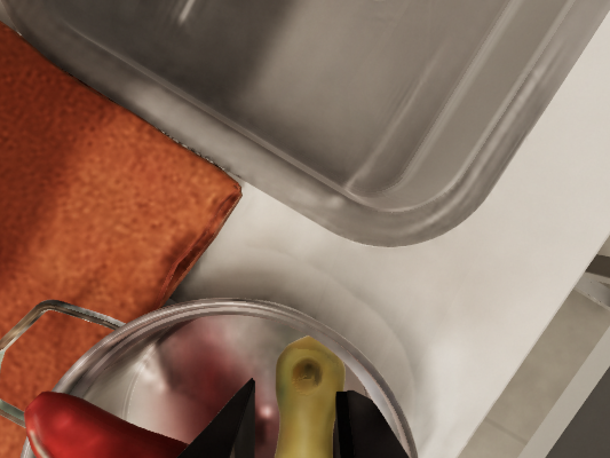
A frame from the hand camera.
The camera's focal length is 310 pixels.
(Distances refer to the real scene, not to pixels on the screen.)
**Question:** How far is the spot at (327, 38) located from the spot at (403, 230)? Round it.
**Answer:** 10 cm.

**Question:** camera to the spot at (511, 115) distance pls
Round it.
**Answer:** 10 cm.

**Question:** Depth comparison between the spot at (354, 79) and the spot at (198, 370): which is farther?
**Answer:** The spot at (354, 79).

**Question:** Estimate the camera's range to the spot at (557, 79). Round it.
**Answer:** 10 cm.

**Question:** Quick one: depth of the spot at (327, 38)? Round it.
**Answer:** 14 cm.

**Question:** What depth does the camera see the spot at (403, 230) at? Round it.
**Answer:** 10 cm.

